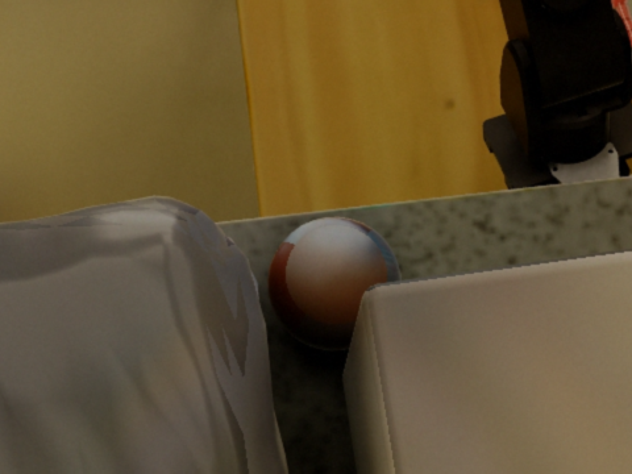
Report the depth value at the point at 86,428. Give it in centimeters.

74.9

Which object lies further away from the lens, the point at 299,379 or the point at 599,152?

point at 599,152

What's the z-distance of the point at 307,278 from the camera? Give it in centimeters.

85.8

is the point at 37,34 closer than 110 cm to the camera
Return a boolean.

false

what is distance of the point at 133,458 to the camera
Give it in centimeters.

74.5

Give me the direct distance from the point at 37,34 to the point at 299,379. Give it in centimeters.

109.8

